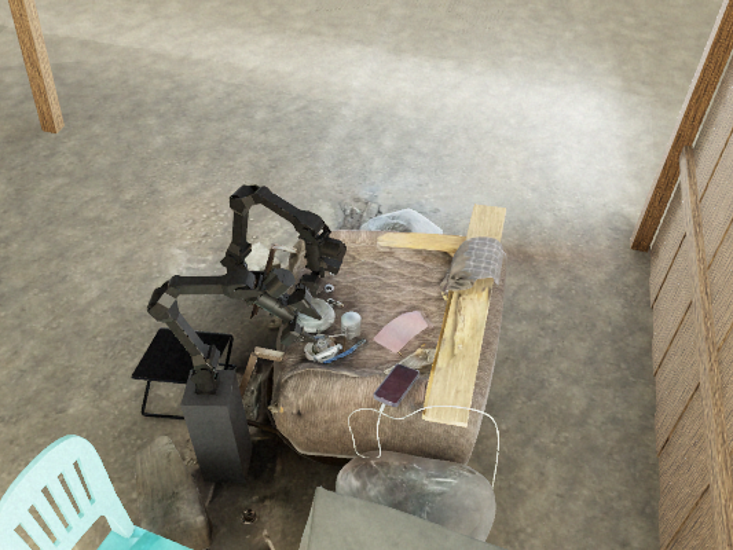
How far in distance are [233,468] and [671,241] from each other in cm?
198.9

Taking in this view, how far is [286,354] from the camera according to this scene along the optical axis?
249.2 cm

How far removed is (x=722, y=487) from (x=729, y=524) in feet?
0.36

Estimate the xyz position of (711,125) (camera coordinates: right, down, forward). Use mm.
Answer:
(1348, -583, 3039)

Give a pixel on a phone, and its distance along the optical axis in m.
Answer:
(388, 389), 2.294 m

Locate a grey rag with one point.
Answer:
(468, 259)

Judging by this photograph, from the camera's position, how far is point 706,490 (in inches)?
89.42

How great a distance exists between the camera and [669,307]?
308.1cm

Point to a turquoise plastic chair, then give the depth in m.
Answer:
[58, 453], 1.768 m

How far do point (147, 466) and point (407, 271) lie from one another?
1062mm

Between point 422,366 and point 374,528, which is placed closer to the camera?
point 374,528

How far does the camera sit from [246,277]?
209.0cm

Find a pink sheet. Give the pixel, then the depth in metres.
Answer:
(409, 327), 2.556 metres

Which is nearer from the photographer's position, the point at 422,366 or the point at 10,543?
the point at 10,543

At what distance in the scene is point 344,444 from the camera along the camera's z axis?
93.81 inches

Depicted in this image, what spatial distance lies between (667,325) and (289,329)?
167.7 centimetres

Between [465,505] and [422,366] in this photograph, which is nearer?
[465,505]

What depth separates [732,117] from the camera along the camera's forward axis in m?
2.76

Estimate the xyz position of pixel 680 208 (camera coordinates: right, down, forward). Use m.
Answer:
(1.300, -0.276, 3.231)

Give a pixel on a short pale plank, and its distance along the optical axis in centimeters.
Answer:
[429, 244], 276.7 centimeters

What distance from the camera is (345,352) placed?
2.48 meters

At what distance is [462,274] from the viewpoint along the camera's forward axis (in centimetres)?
257.7
